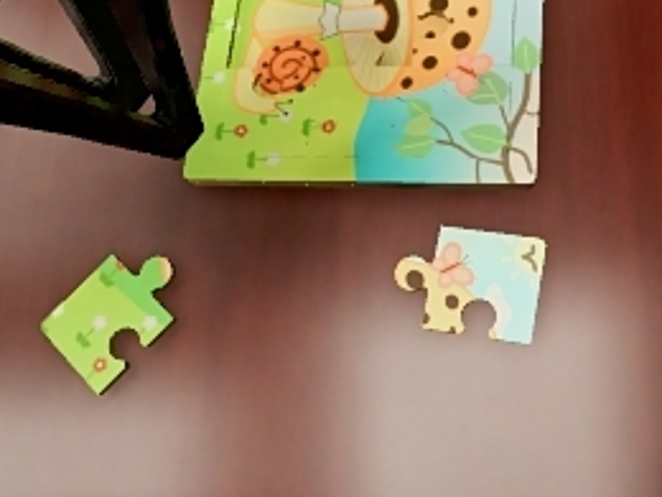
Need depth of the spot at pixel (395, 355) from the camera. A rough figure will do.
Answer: about 17 cm
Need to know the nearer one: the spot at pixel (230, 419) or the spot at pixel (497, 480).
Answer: the spot at pixel (497, 480)
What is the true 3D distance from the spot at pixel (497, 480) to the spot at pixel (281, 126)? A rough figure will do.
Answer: about 17 cm
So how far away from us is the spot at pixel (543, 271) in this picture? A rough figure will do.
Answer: about 17 cm
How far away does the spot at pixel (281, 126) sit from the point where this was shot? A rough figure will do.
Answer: about 22 cm
